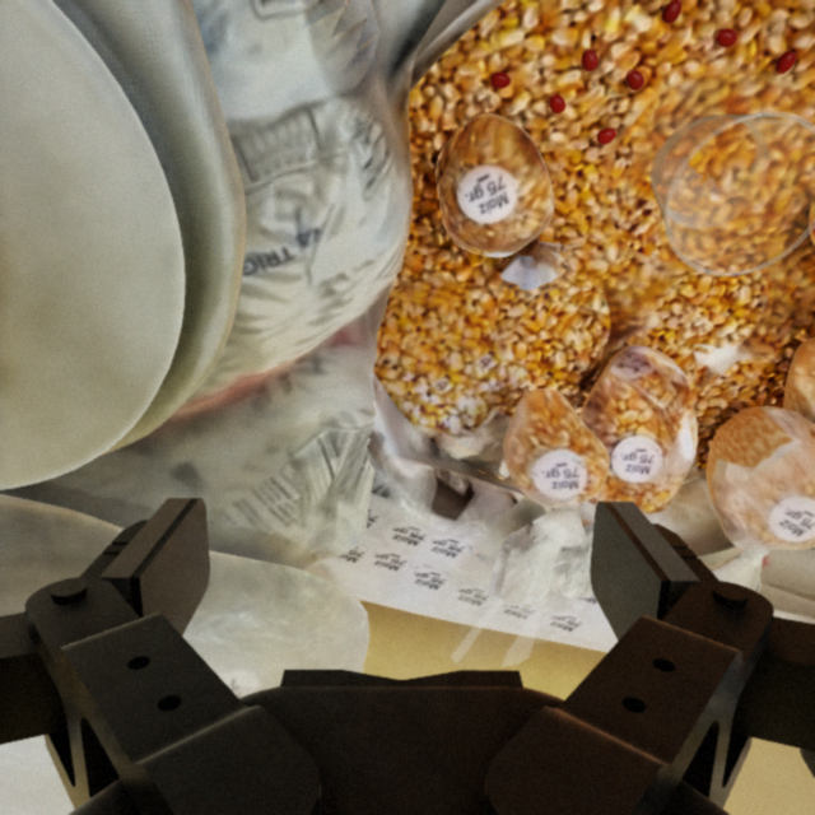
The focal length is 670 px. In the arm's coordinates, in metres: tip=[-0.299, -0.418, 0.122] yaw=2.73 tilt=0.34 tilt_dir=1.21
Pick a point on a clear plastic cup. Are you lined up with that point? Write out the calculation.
Clear plastic cup: pixel (769, 198)
Spot straight below the gripper: (396, 272)
Offset right in the image ~ 0.196 m
Offset up in the image ~ 0.007 m
Image right, in the arm's axes = (cos(yaw), sin(yaw)) = (cos(2.73), sin(2.73)) = (-0.916, 0.400)
Image up, in the arm's axes = (-sin(yaw), cos(yaw)) = (-0.400, -0.916)
Move = offset right * image right + offset up * image up = 0.196 * (-0.916, 0.400) + 0.007 * (-0.400, -0.916) = (-0.182, 0.072) m
Goal = tip + move = (-0.299, -0.418) + (-0.182, 0.072) = (-0.481, -0.346) m
Length of the move = sqrt((-0.182)**2 + 0.072**2) = 0.196 m
Lined up (within 0.02 m)? 0.196 >= 0.02, so no
